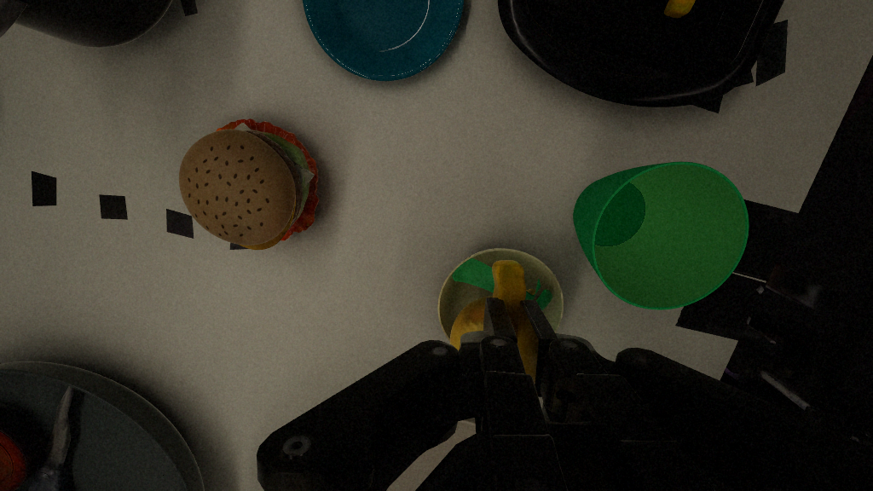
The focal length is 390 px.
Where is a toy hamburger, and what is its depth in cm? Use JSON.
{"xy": [254, 190], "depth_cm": 21.7}
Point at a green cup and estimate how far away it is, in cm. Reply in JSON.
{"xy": [650, 264], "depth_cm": 24.7}
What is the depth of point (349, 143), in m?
0.27
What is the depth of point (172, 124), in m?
0.27
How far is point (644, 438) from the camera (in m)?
0.08
